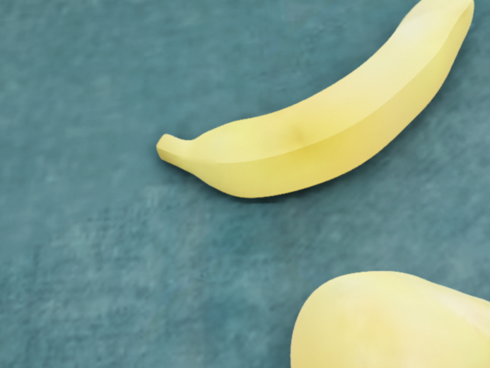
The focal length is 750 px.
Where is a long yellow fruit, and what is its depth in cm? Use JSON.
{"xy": [345, 141], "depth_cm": 32.2}
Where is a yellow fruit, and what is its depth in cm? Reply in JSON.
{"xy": [350, 326], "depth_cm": 24.0}
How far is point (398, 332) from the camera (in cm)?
24.0
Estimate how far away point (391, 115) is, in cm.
33.3
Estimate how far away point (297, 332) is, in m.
0.262
